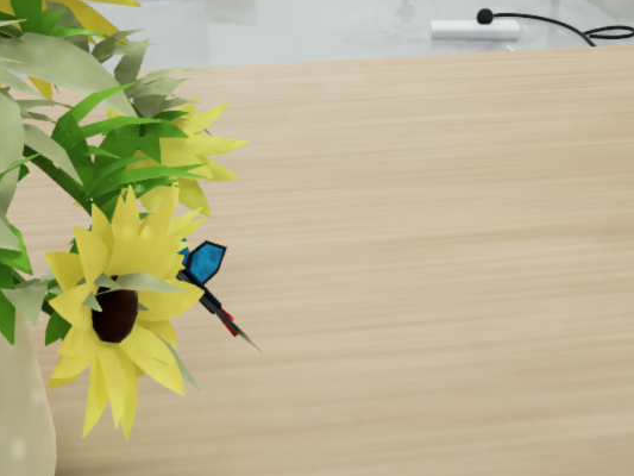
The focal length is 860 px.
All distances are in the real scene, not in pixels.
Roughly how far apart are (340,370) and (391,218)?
93 mm

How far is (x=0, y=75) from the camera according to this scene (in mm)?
147

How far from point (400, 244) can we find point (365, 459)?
0.108 m

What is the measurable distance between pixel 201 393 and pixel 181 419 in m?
0.011

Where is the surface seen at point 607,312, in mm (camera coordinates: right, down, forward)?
(90, 23, 262)

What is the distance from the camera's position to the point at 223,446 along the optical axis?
0.712 ft

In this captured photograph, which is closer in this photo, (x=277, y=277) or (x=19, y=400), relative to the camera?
(x=19, y=400)

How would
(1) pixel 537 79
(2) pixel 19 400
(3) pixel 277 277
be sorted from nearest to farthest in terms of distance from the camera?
(2) pixel 19 400
(3) pixel 277 277
(1) pixel 537 79

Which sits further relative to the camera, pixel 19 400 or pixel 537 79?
pixel 537 79

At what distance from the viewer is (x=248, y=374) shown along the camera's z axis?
24.2 centimetres

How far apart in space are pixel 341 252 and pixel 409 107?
0.145m

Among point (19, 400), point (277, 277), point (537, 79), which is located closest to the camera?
point (19, 400)

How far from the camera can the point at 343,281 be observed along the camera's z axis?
0.284 metres

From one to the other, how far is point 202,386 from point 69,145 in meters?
0.098

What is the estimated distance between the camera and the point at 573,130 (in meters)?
0.390

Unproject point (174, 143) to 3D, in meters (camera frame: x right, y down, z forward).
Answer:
(-0.034, -0.023, 0.208)

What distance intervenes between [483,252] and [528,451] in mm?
99

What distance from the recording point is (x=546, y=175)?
0.349 metres

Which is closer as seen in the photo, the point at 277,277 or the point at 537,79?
the point at 277,277

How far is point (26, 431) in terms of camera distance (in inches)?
6.69

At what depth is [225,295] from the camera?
0.279 m

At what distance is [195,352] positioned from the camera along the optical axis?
25.2 cm

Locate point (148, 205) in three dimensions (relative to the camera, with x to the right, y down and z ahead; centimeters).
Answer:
(-3.9, -0.8, 20.0)
